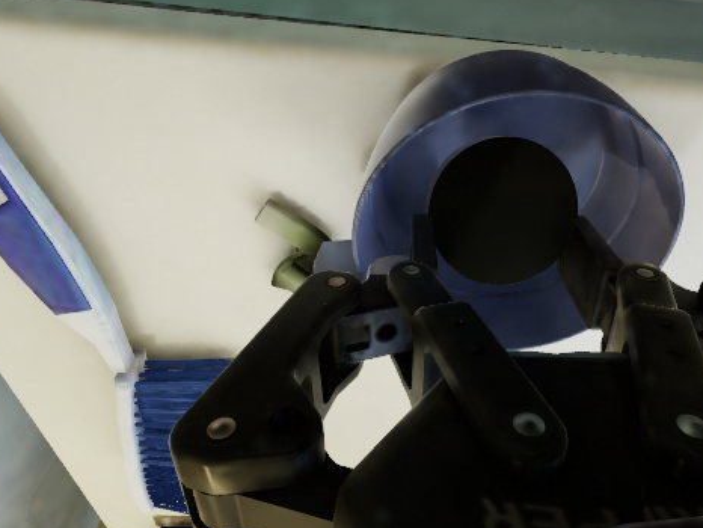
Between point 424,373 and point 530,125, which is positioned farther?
point 530,125

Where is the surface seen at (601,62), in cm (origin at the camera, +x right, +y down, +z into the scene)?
(9.6, -7.7, 17.7)

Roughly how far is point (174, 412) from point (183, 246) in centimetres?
11.5

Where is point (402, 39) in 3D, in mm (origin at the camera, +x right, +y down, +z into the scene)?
(20, -85, 185)

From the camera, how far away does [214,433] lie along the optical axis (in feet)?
0.27

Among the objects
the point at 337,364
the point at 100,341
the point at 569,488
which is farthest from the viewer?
the point at 100,341

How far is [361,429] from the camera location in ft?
1.10

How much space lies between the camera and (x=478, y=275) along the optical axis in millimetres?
162

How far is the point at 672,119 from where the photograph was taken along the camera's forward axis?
0.17m

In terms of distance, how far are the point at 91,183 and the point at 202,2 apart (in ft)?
0.29

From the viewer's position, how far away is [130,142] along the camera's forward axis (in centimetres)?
20.8

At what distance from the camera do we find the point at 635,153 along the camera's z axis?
0.16 metres

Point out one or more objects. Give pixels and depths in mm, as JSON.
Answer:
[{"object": "blue brush", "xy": [20, 210], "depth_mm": 214}, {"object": "black disc", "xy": [510, 183], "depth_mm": 153}]

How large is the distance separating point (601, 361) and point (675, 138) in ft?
0.43

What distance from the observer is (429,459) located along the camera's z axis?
78 mm

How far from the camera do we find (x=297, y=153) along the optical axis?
202mm

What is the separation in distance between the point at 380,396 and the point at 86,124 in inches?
8.22

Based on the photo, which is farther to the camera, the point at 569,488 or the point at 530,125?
the point at 530,125
